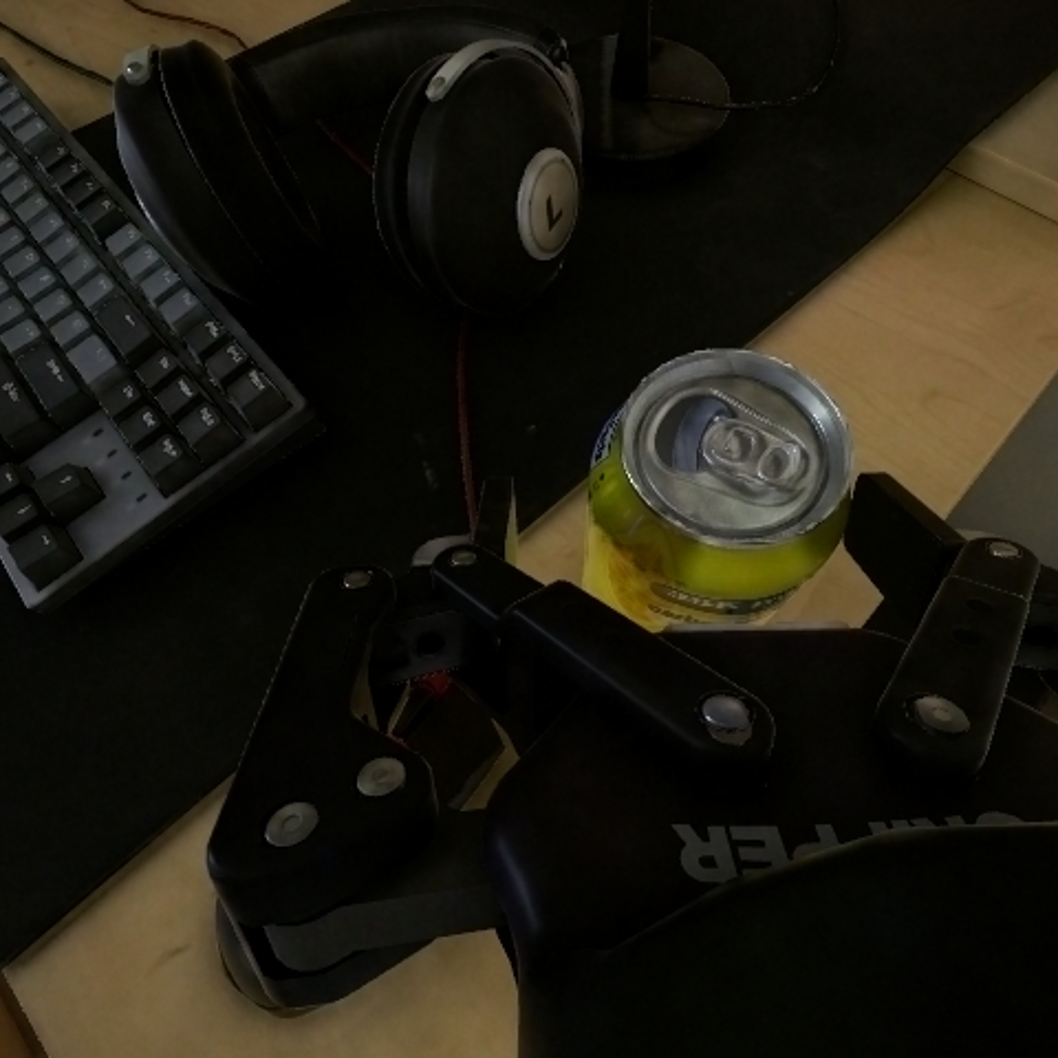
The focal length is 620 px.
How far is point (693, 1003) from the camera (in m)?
0.04
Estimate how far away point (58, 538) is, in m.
0.24
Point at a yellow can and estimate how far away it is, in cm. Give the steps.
Position in the image: (739, 508)
Edge pixels: (588, 483), (850, 501)
Span in the image = sqrt((850 - 588)^2 + (501 - 483)^2) = 263 px
Actual span ≈ 6.2 cm
Distance = focal length * actual span / span in the image = 620 * 6.2 / 263 = 14.6 cm
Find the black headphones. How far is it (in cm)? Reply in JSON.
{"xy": [452, 73], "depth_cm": 23.6}
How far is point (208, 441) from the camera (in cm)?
24.9
